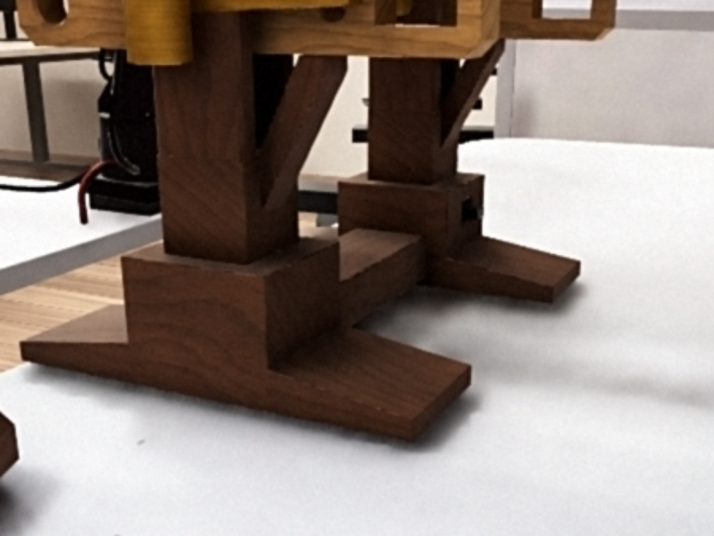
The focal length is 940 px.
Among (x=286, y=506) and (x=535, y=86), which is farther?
(x=535, y=86)

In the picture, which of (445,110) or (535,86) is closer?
(445,110)

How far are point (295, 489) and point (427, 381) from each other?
0.052 m

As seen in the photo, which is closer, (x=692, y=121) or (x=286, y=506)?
(x=286, y=506)

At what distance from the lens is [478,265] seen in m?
0.336

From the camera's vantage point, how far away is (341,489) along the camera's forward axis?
8.05 inches

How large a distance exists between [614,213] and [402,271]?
196 mm

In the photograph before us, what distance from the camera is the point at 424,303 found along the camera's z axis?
33.5 cm

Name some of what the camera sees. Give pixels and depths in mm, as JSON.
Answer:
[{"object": "trestle", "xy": [264, 319], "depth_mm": 231}]

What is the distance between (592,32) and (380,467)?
172 mm

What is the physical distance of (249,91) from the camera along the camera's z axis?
0.756 ft

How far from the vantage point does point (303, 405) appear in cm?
23.2

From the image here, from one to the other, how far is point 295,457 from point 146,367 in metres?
0.057

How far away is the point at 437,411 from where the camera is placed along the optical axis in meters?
0.233

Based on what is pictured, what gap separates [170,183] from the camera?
0.243 metres

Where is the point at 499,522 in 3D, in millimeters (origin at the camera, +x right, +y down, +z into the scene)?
(29, 53, 190)

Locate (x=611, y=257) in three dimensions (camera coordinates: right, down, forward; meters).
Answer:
(0.108, -0.004, 0.396)

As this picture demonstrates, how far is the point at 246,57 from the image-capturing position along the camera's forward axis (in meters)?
0.228
